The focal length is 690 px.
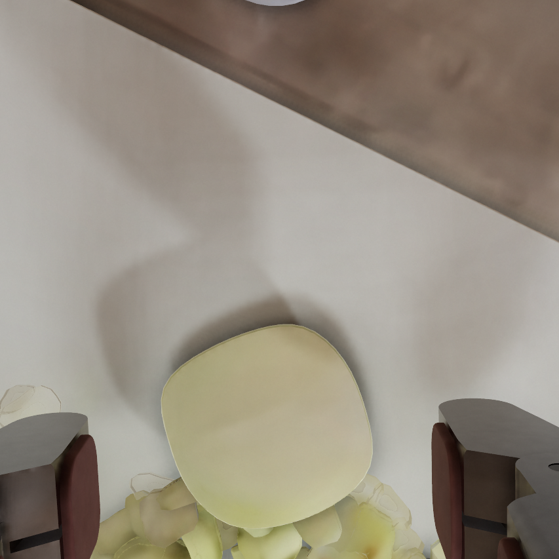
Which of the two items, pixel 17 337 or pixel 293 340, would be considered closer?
pixel 293 340

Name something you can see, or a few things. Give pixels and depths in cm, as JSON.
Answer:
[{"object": "pale rounded vegetable", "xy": [253, 459], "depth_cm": 22.5}]

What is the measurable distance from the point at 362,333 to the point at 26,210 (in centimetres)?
12.5

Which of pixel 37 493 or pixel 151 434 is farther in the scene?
pixel 151 434

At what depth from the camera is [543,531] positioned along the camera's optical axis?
0.348 feet

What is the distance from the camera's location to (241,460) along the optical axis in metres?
0.225

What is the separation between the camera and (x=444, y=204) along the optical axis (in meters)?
0.240

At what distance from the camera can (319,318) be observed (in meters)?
0.243

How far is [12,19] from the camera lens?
9.27 inches

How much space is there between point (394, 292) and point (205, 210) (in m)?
0.073

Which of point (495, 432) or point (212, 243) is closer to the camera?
point (495, 432)

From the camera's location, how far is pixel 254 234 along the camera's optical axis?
0.241 m

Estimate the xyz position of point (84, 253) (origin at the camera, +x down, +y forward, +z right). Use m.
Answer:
(-0.009, 0.241, -0.068)

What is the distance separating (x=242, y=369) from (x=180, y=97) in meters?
0.096

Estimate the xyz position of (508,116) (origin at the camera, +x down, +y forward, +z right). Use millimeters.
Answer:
(-58, 247, 82)

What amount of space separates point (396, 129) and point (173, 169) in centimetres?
8.1

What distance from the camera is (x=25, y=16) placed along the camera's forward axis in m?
0.235

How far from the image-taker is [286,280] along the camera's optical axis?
0.242 meters
